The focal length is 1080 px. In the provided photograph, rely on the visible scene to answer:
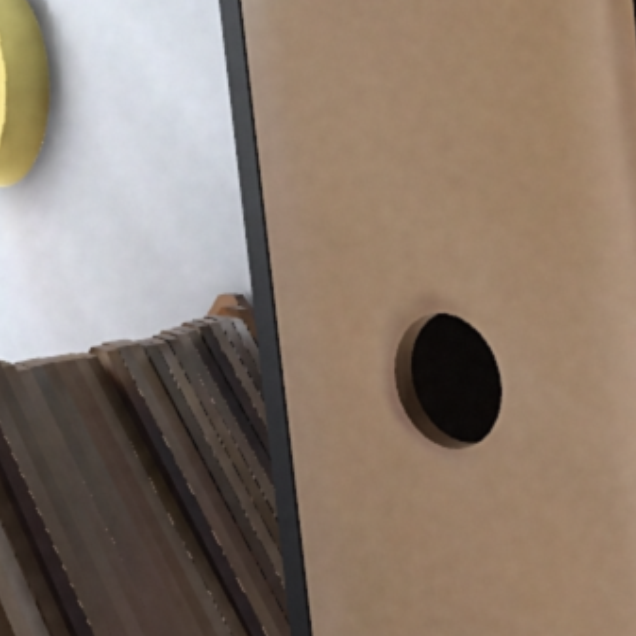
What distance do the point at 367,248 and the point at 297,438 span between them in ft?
0.159

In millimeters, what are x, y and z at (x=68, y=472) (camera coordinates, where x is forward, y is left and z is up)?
(364, 83, -51)

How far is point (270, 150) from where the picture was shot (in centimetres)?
22.9

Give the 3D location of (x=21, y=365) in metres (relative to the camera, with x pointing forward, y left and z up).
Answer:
(0.385, 0.105, -0.016)

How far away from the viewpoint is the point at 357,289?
0.216 meters

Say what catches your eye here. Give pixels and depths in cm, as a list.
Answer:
- yellow tape roll [8,34]: 52.1 cm

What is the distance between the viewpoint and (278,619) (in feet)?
1.208

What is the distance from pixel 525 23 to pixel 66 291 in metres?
0.408

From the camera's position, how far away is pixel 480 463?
0.200 metres

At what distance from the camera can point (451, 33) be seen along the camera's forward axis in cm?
19.0

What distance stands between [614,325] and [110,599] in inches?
8.67

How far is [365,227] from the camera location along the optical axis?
212 millimetres

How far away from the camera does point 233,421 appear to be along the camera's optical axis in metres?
0.406

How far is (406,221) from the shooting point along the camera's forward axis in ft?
0.669

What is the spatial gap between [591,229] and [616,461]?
3.9 cm
